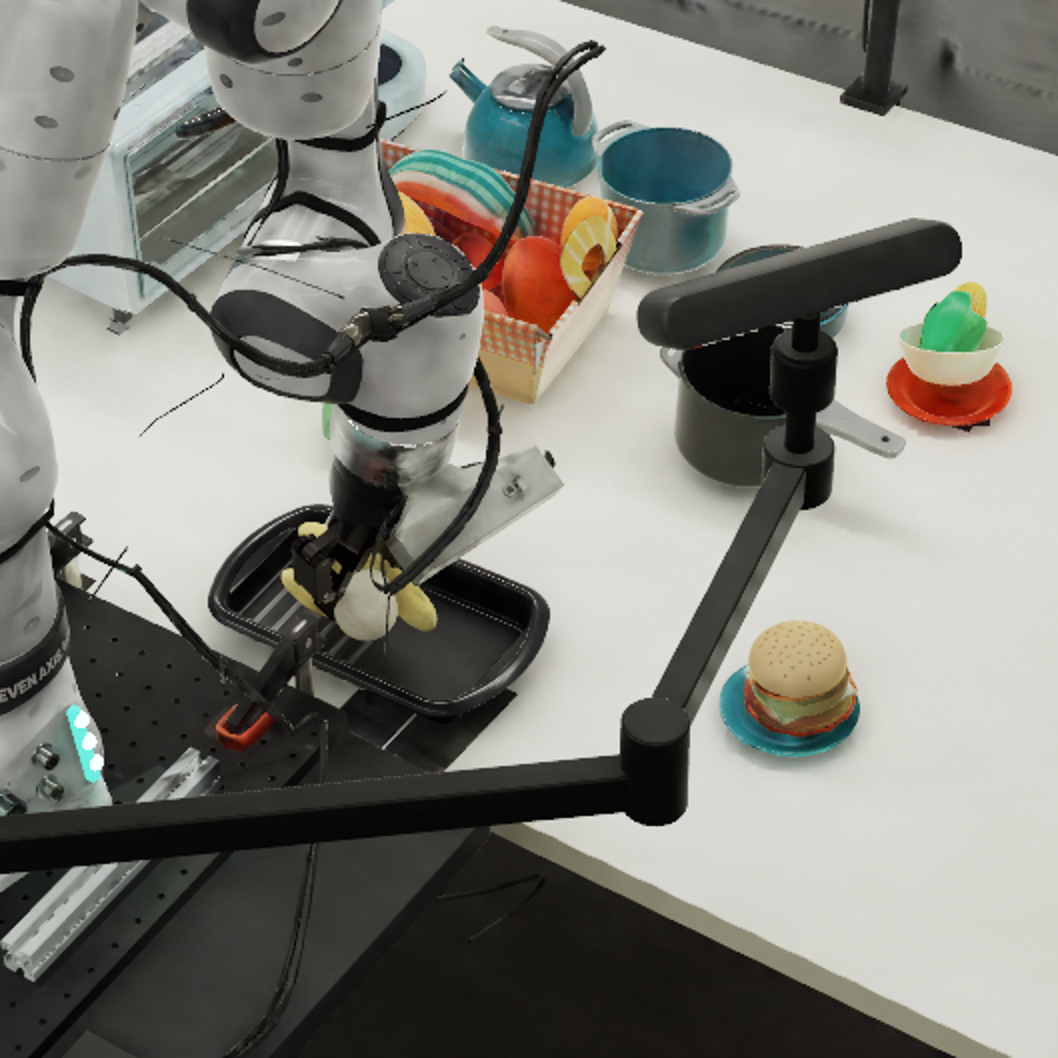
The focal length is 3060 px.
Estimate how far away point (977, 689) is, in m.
2.212
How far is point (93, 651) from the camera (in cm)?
222.7
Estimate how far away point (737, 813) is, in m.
2.149
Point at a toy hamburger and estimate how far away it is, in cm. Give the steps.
Position in the image: (779, 693)
Edges: (786, 622), (809, 735)
Span in pixels = √((809 − 786)² + (735 − 622)²) = 115 px
Real span ≈ 8.3 cm
Depth = focal length × real span / span in pixels = 3060 × 8.3 / 115 = 220.9 cm
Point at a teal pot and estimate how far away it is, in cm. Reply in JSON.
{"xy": [651, 161], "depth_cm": 265.3}
